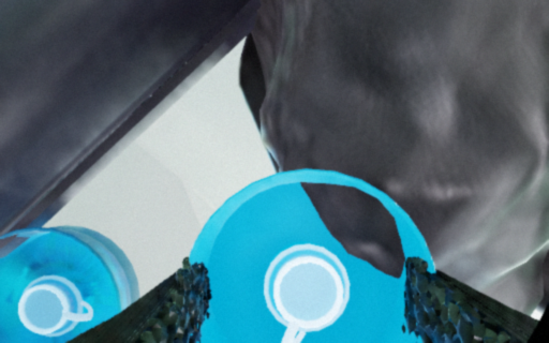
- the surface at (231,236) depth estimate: 116 millimeters
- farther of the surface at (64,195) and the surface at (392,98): The surface at (64,195)
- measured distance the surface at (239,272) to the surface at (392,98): 62 millimeters
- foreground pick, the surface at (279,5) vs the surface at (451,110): The surface at (451,110)
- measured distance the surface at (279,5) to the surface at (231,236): 72 millimeters
